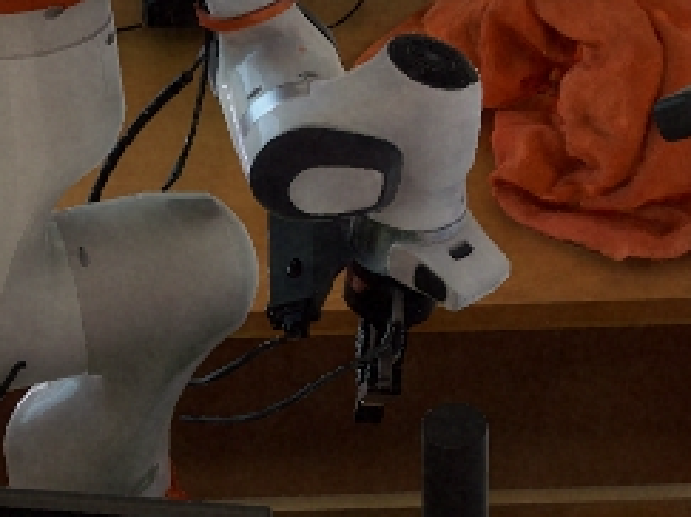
Q: For the spot at column 191, row 399 and the spot at column 390, row 92, whose distance to the camera is larger?
A: The spot at column 191, row 399.
Q: The spot at column 501, row 353 — depth? A rough figure will do.
A: 2.7m.
Q: how far away is the spot at column 302, row 242 from the camera in this shot
A rough figure will do.
A: 2.2m.
Q: Tell me the distance from the viewpoint to the spot at column 331, row 140. A rough figure will do.
A: 2.1m.
Q: Distance of the spot at column 393, row 453 from the lens? A rough figure will do.
A: 2.6m.
